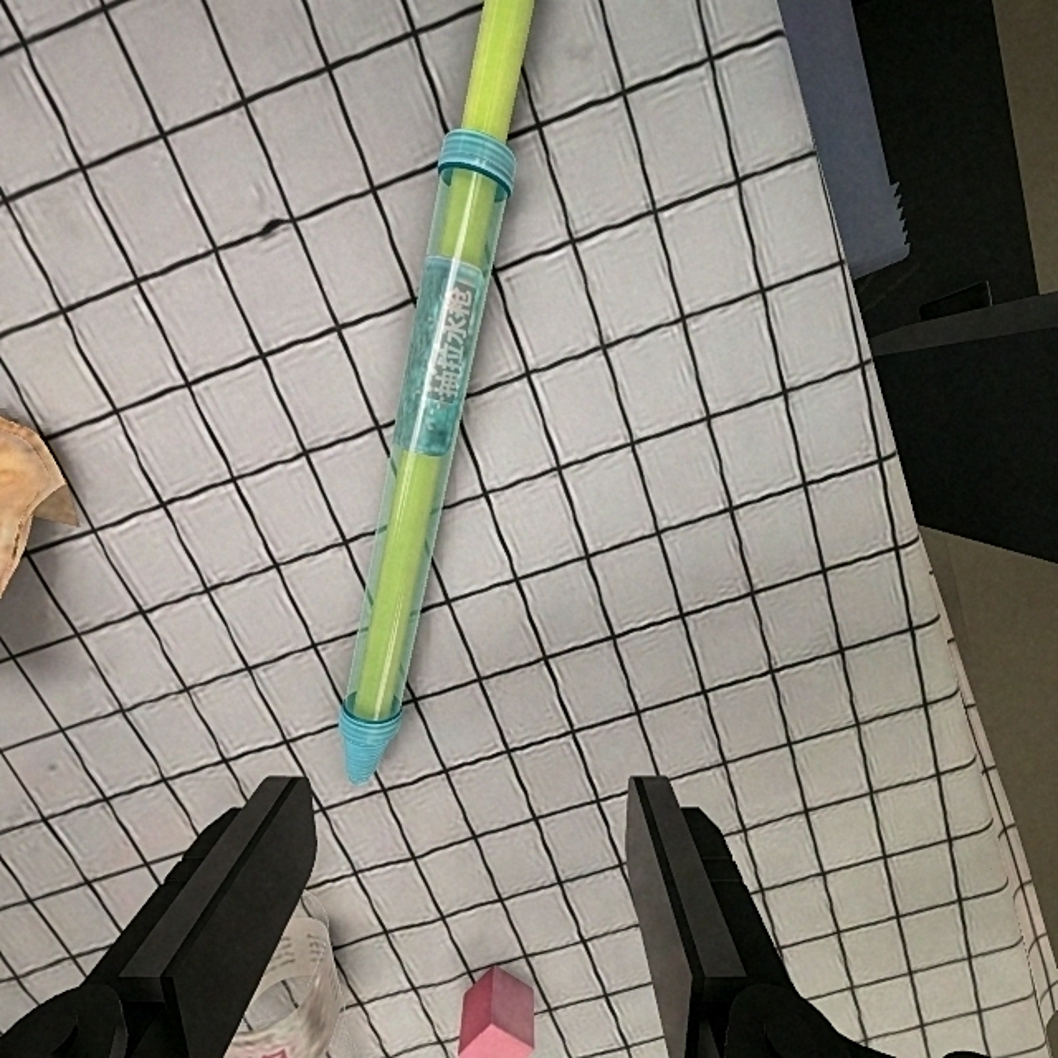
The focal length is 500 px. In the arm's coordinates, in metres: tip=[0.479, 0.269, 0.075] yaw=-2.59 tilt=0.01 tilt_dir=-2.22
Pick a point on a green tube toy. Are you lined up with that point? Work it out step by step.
Green tube toy: pixel (412, 508)
Where the gripper would land: (502, 566)
Offset right in the image: about -0.038 m
Offset up in the image: about 0.036 m
Image right, in the arm's axes = (cos(yaw), sin(yaw)) = (cos(-2.59), sin(-2.59)) = (-0.852, -0.524)
Image up, in the arm's axes = (-sin(yaw), cos(yaw)) = (0.524, -0.852)
Move = offset right * image right + offset up * image up = -0.038 * (-0.852, -0.524) + 0.036 * (0.524, -0.852) = (0.051, -0.011) m
New position = tip + move = (0.479, 0.269) + (0.051, -0.011) = (0.530, 0.258) m
Distance to move = sqrt(0.051^2 + (-0.011)^2) = 0.052 m
Lined up (within 0.02 m)? 0.052 >= 0.02, so no
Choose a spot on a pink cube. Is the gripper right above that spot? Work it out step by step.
Pink cube: pixel (485, 1024)
Where the gripper would land: (502, 566)
Offset right in the image: about -0.011 m
Offset up in the image: about -0.266 m
Image right, in the arm's axes = (cos(yaw), sin(yaw)) = (cos(-2.59), sin(-2.59)) = (-0.852, -0.524)
Image up, in the arm's axes = (-sin(yaw), cos(yaw)) = (0.524, -0.852)
Move = offset right * image right + offset up * image up = -0.011 * (-0.852, -0.524) + (-0.266) * (0.524, -0.852) = (-0.130, 0.232) m
New position = tip + move = (0.479, 0.269) + (-0.130, 0.232) = (0.349, 0.501) m
Distance to move = sqrt((-0.130)^2 + 0.232^2) = 0.266 m
Lined up (within 0.02 m)? 0.266 >= 0.02, so no
